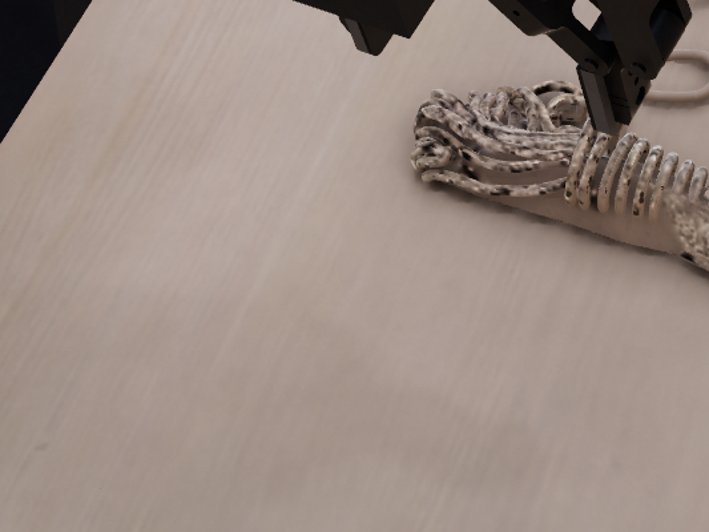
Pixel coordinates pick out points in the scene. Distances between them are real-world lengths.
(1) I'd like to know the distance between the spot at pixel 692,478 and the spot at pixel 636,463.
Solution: 0.9 in.
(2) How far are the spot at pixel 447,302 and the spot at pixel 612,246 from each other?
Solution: 3.1 in.
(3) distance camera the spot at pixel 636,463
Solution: 40.1 in.
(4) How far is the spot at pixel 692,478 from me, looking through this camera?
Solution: 39.9 in.
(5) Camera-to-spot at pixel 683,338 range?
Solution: 42.1 in.
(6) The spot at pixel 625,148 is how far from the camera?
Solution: 43.4 in.
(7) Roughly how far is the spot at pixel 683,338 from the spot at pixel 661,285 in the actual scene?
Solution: 1.3 in.
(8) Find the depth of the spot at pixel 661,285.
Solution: 43.0 in.
